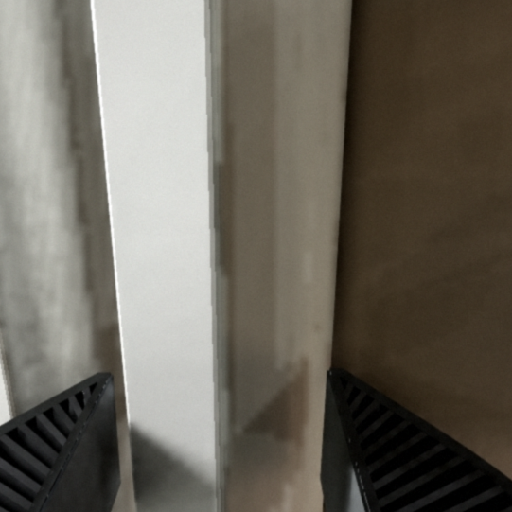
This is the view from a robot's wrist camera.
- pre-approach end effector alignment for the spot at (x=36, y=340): 39 millimeters left; 14 millimeters up
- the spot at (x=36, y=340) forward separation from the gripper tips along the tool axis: 9 millimeters
